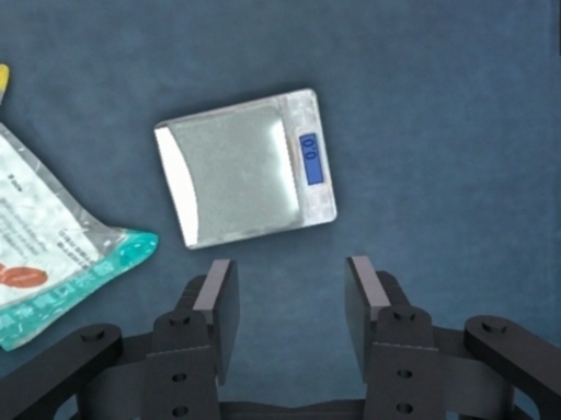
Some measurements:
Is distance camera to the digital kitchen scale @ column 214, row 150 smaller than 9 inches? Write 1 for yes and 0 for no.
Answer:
0
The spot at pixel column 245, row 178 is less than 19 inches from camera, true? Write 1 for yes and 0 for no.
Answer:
1
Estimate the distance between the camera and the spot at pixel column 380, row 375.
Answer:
3.2 inches
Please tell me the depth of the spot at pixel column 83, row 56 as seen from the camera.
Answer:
14.5 inches
